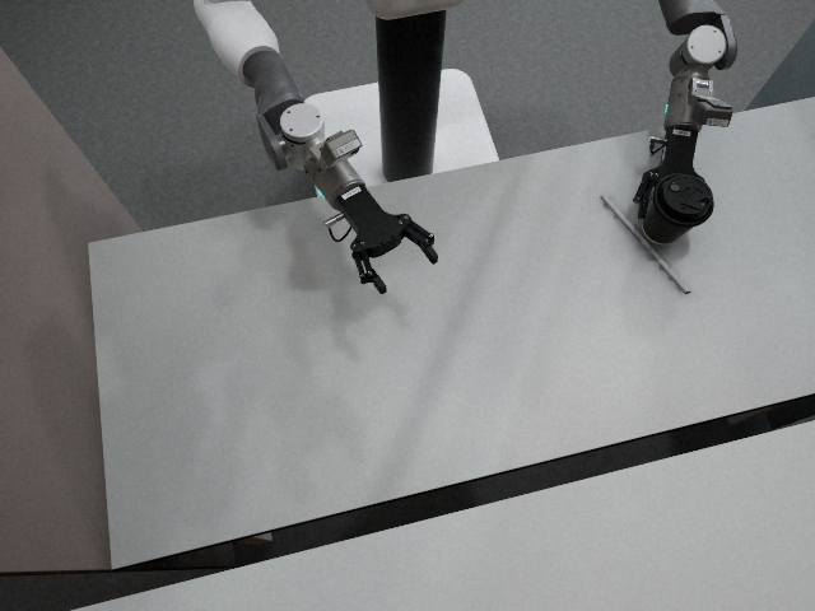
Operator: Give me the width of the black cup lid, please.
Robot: ~8.9 centimetres
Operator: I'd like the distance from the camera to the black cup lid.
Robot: ~94.7 centimetres
